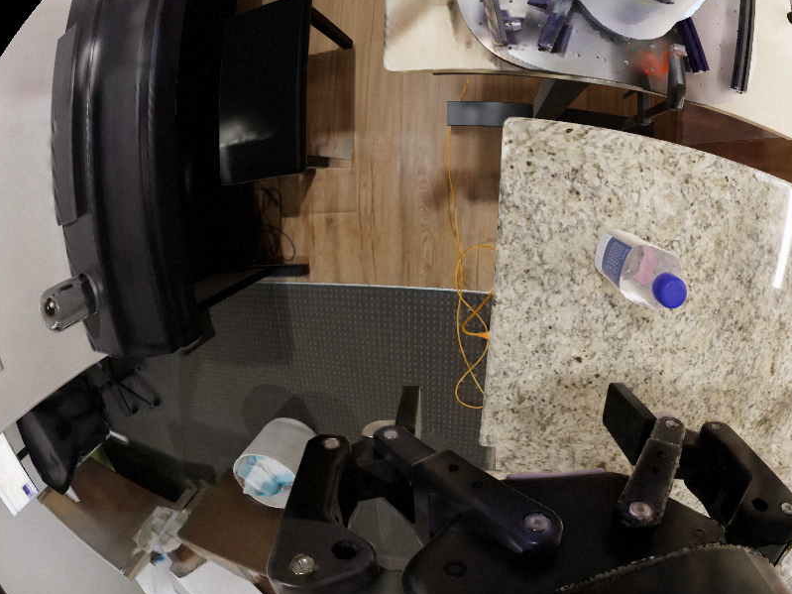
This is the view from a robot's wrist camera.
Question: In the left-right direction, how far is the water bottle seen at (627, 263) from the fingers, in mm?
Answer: Right by 149 millimetres

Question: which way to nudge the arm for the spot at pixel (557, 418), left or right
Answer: Right

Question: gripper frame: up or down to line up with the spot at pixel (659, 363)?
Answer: Down

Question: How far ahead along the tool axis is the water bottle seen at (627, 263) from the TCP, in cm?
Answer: 17.6 centimetres

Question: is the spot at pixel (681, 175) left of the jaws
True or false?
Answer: False

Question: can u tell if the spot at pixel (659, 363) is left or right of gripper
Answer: Right

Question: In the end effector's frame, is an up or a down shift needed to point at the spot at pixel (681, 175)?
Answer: Up

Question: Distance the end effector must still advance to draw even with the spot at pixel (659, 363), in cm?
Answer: 30.2 centimetres

